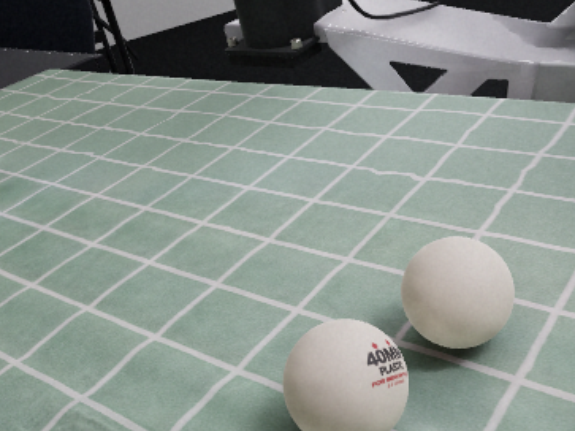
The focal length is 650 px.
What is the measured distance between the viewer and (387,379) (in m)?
0.192

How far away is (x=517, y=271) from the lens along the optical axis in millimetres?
268

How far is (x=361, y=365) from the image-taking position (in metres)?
0.191

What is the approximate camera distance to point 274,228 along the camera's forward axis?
338 millimetres

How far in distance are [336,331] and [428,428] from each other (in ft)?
0.152

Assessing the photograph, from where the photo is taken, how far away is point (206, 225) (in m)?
0.357

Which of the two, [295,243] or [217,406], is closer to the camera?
[217,406]

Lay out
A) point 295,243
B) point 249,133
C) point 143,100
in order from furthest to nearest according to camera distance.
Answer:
1. point 143,100
2. point 249,133
3. point 295,243

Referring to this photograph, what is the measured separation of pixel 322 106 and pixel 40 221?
204 millimetres

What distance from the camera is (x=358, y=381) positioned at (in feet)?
0.620

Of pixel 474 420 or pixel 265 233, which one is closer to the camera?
pixel 474 420

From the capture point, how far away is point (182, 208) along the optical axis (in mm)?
378

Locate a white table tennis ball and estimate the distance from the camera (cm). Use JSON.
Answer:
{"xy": [447, 308], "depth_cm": 21.6}

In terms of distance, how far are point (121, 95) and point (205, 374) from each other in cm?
39.2

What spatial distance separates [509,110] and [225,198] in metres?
0.184

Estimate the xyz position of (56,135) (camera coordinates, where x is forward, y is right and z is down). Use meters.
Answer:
(0.531, -0.185, -0.064)

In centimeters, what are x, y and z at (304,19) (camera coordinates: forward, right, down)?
(53.5, 1.5, -16.1)

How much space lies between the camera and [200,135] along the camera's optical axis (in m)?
0.469
